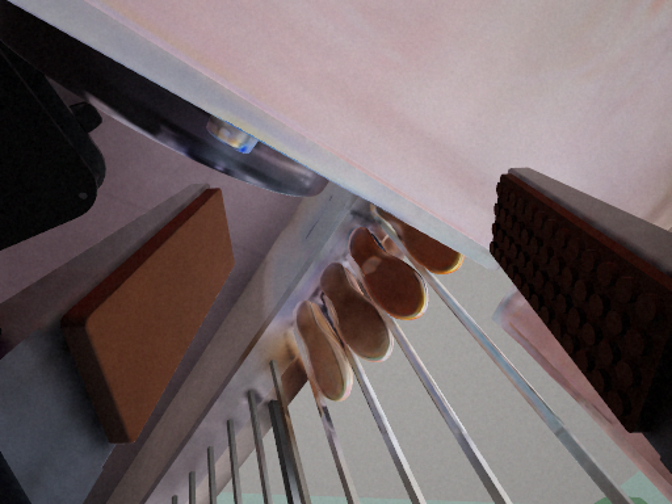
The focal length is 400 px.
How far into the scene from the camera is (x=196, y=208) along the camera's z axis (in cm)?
7.8

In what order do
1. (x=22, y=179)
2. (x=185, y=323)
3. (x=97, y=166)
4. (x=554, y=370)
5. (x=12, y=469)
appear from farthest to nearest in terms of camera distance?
(x=97, y=166)
(x=22, y=179)
(x=554, y=370)
(x=185, y=323)
(x=12, y=469)

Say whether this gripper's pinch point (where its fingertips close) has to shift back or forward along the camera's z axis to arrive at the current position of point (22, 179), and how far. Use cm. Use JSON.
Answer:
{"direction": "forward", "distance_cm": 55.0}

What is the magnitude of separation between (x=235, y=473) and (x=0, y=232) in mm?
772

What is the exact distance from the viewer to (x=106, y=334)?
0.157 ft

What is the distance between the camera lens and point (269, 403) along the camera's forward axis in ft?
4.011

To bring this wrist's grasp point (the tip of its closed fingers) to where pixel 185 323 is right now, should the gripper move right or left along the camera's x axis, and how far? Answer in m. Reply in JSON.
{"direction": "left", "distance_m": 0.032}

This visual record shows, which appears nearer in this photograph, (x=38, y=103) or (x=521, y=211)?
(x=521, y=211)

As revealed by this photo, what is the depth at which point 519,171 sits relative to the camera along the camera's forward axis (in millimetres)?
86

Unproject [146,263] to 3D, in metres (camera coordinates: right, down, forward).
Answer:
(-0.027, 0.002, 0.057)

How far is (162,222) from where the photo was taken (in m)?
0.070

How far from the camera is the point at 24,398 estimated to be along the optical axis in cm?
3.9

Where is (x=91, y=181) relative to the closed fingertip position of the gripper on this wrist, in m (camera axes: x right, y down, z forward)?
(-0.426, -0.111, 0.583)

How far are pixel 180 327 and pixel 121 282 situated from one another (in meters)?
0.019

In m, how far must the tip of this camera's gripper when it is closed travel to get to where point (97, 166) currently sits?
0.821

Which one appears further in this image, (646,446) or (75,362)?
(646,446)

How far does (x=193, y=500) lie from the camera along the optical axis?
1.174 m

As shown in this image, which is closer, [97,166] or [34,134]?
[34,134]

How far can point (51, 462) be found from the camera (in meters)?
0.042

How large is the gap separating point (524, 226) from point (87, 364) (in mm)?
75

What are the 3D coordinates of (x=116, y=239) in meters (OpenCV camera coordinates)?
(-0.035, -0.002, 0.063)

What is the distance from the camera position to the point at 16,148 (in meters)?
0.626

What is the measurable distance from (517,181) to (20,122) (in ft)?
2.505

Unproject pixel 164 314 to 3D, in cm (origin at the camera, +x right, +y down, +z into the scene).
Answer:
(-2.7, 1.0, 6.2)

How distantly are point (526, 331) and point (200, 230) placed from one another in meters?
0.551

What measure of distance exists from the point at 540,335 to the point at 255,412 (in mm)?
803

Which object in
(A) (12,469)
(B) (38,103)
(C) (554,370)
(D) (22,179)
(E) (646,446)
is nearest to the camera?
(A) (12,469)
